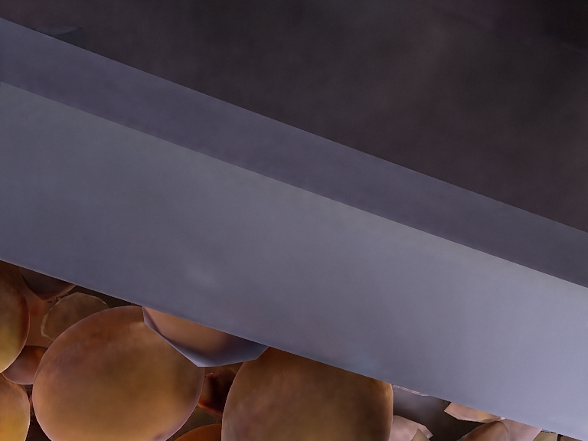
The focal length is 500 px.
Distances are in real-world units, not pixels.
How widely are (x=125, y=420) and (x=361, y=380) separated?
0.185 feet

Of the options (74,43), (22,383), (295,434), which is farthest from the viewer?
(74,43)

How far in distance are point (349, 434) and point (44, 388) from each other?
0.073m

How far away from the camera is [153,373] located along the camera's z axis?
0.388 ft

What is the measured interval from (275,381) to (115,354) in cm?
4.1

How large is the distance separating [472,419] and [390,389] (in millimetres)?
47

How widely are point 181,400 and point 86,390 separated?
22 mm

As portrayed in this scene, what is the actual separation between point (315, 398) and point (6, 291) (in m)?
0.085

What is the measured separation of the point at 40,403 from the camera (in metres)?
0.118

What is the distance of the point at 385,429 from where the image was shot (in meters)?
0.105

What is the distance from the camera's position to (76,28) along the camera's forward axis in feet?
1.597

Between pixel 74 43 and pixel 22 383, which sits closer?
pixel 22 383

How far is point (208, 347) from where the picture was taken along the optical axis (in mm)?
99

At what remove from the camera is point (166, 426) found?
12.2 cm

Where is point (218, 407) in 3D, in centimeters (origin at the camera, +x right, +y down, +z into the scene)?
(-2.0, 5.1, 13.4)

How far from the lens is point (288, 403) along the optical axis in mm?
100

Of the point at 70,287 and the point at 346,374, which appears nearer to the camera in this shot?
the point at 346,374

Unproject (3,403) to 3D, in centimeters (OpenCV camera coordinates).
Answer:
(-8.2, 5.1, 13.9)

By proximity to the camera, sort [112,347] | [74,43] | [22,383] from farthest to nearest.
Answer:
[74,43]
[22,383]
[112,347]

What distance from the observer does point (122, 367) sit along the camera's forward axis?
11.6cm

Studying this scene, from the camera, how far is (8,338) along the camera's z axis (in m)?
0.124

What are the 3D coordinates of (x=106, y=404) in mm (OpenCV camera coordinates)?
(-43, 42, 114)
